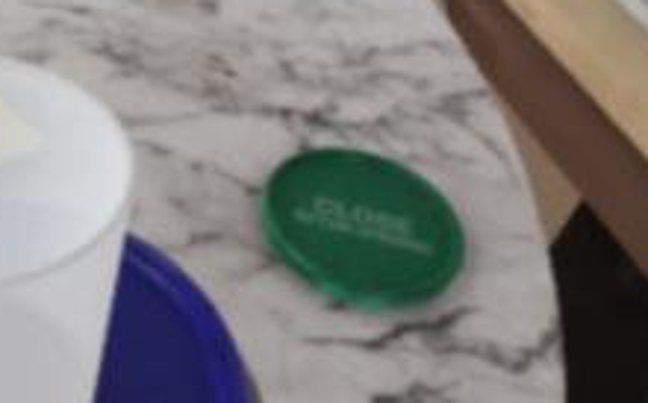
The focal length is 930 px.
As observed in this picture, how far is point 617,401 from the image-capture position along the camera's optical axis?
67.5 centimetres

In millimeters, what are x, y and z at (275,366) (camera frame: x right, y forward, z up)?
(-17, 325, -58)

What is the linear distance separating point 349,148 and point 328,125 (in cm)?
1.7

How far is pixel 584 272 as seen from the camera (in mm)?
694

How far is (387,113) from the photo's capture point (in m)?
0.46

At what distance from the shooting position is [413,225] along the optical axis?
39.6 centimetres

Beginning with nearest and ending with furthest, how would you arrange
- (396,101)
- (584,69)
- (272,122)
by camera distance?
(272,122)
(396,101)
(584,69)

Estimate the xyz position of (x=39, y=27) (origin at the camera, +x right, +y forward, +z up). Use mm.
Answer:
(-135, 429, 83)

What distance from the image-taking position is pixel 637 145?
2.001ft

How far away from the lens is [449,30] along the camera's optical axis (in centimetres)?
53.9

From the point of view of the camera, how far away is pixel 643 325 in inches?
25.55

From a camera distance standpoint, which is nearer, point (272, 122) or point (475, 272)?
point (475, 272)

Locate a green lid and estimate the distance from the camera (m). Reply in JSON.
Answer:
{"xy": [334, 195], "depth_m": 0.394}

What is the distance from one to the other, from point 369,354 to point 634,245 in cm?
34.2

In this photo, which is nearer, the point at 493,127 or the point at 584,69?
the point at 493,127

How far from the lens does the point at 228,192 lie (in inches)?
15.10

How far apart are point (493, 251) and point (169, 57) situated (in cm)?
17.7

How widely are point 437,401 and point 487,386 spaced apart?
0.077ft
